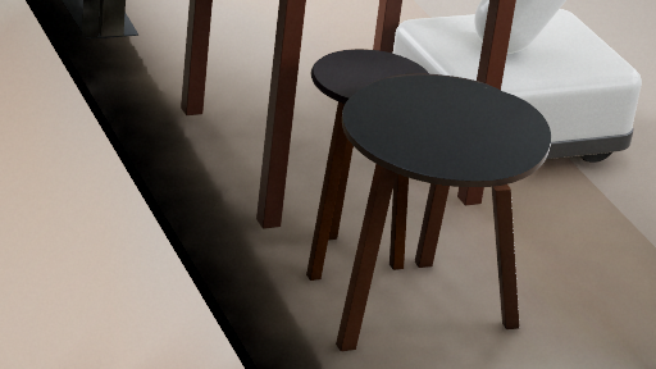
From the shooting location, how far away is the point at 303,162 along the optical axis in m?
5.162

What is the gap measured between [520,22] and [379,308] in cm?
100.0

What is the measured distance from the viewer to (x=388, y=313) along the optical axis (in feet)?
14.972

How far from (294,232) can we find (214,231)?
0.201 meters

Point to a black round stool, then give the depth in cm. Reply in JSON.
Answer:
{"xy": [482, 140], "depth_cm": 418.5}

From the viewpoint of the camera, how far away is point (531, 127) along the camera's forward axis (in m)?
4.264

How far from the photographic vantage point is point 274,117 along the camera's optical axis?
4.679 meters

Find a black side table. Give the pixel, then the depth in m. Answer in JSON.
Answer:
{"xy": [372, 67], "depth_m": 4.530}

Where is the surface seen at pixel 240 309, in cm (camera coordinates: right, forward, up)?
(-20.6, 450.9, -29.3)

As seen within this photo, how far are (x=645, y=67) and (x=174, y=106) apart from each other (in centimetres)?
152.1

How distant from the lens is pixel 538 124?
427.9 cm

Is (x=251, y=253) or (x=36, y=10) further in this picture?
(x=36, y=10)

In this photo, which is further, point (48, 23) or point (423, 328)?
point (48, 23)

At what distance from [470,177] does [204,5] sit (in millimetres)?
1375

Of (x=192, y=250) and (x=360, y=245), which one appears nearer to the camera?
(x=360, y=245)

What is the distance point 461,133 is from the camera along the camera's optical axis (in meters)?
4.201

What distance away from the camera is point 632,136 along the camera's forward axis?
17.439ft

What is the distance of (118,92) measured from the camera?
5.394m

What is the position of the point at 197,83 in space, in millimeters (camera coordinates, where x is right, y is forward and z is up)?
(-357, 5279, 276)
